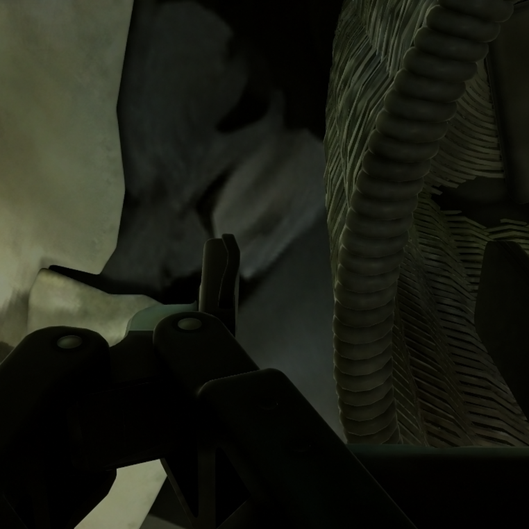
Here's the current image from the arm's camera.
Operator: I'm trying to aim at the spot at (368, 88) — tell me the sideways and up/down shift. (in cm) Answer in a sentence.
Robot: Pointing the fingers straight at the spot at (368, 88) calls for a shift of 0.4 centimeters to the right and 3.6 centimeters up.
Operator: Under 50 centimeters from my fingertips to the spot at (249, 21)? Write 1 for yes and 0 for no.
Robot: 1
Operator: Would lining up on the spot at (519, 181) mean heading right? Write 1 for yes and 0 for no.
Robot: 1
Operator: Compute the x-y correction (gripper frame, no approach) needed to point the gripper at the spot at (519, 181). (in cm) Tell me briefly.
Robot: Move 12.4 centimeters to the right and 5.5 centimeters down.
